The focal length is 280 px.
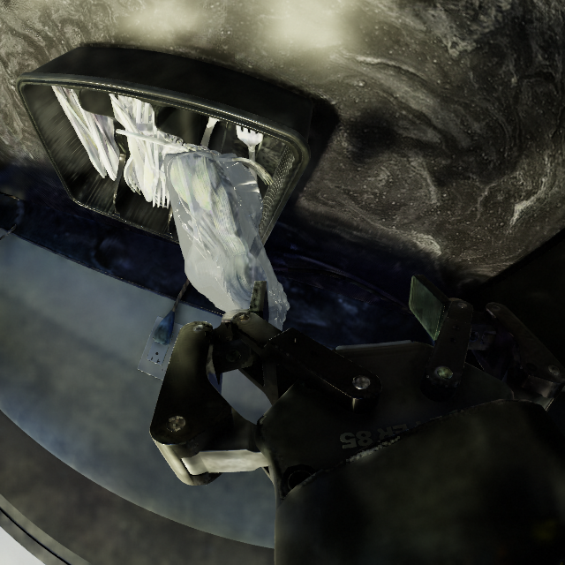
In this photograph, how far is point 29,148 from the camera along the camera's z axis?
1.091 ft

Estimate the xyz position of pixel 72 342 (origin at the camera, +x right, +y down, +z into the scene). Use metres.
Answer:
(-0.433, 0.123, 0.450)

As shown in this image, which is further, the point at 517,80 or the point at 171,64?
the point at 171,64

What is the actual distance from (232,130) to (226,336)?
22.9 cm

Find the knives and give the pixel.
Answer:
[101,161]

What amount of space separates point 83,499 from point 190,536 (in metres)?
0.19

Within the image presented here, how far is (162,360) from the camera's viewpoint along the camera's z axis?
45.9 centimetres

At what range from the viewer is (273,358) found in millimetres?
90

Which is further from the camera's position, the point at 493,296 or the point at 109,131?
the point at 493,296

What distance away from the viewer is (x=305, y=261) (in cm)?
46.1

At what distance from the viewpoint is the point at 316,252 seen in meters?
0.42

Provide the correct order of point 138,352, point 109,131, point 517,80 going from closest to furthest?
point 517,80 < point 109,131 < point 138,352

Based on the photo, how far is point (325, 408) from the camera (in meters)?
0.07

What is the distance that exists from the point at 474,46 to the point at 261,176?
0.24m

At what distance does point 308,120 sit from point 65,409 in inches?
24.62

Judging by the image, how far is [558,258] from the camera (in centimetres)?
20.1

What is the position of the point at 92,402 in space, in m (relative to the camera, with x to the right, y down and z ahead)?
(-0.366, 0.230, 0.411)

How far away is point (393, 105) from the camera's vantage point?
0.18m
